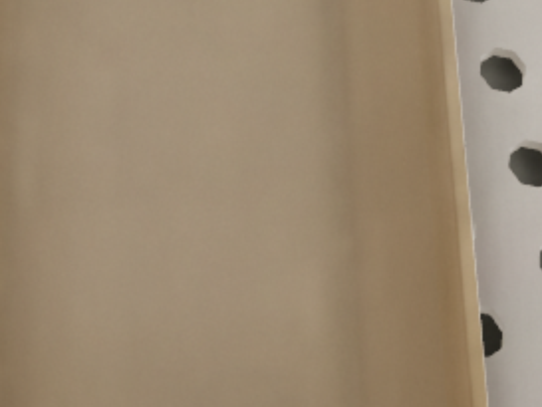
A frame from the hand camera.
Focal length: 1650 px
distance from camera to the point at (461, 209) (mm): 142
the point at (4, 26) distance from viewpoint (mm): 163
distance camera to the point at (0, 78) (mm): 160
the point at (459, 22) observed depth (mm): 169
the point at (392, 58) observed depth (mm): 158
